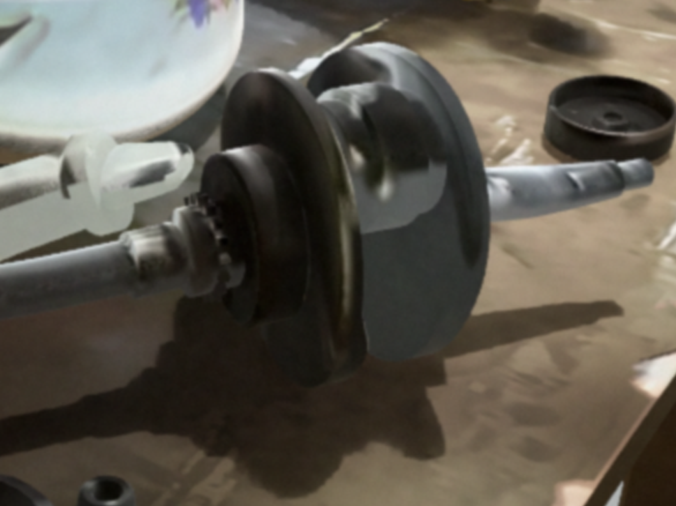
**Question:** the dark round cap located at x=615, y=133 further than 59 cm from cam
Return a boolean.
**Answer:** True

**Question:** Give the depth of the steel crankshaft located at x=286, y=245 relative to the camera.
**Answer:** 59.1 cm.

**Question:** Give me the range from the camera to point x=9, y=265.
**Answer:** 58.2 cm.

**Question:** I need to know which of point x=136, y=182 and point x=609, y=113 is farther from the camera.
**Answer:** Point x=609, y=113.

**Question:** Please tell me the depth of point x=39, y=60 as seen from the camera.
**Answer:** 69.3 cm.

